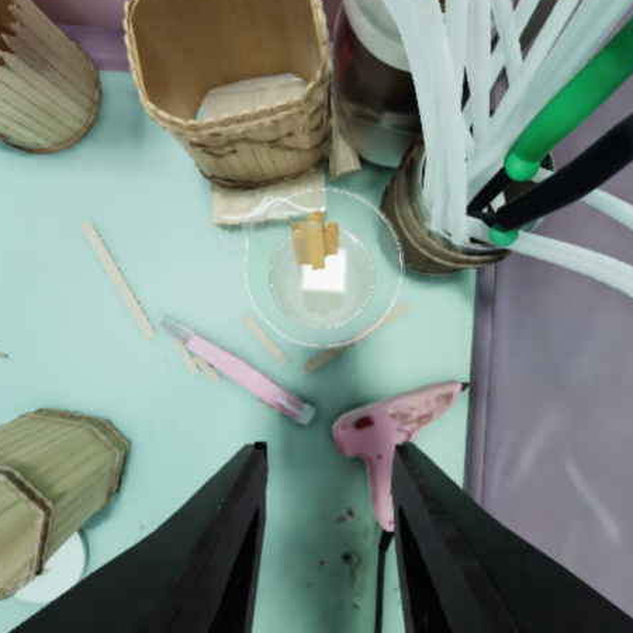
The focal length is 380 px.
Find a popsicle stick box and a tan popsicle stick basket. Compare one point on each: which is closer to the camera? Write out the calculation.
Popsicle stick box: pixel (2, 502), depth ≈ 31.6 cm
Tan popsicle stick basket: pixel (218, 4), depth ≈ 23.1 cm
Depths: 23.1 < 31.6
Closer to the camera: tan popsicle stick basket
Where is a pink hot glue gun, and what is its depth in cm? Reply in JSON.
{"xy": [363, 431], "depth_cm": 32.0}
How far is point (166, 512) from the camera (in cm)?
34.6
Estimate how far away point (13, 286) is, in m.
0.342
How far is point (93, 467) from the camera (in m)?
0.292
